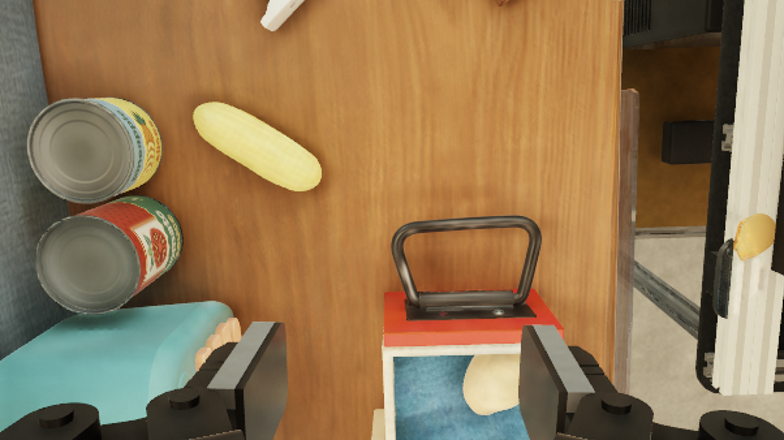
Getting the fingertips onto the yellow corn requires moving 9 centimetres to the left, 2 centimetres up and 29 centimetres forward.
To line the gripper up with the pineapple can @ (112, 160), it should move 18 centimetres to the left and 2 centimetres up.
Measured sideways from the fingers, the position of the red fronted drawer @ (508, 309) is 7 centimetres to the right.
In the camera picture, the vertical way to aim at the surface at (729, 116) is up.
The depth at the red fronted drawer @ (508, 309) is 44 centimetres.
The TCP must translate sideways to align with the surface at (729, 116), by 24 centimetres to the right.
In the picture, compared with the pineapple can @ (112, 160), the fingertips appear lower.
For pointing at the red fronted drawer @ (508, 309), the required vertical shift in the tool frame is down.
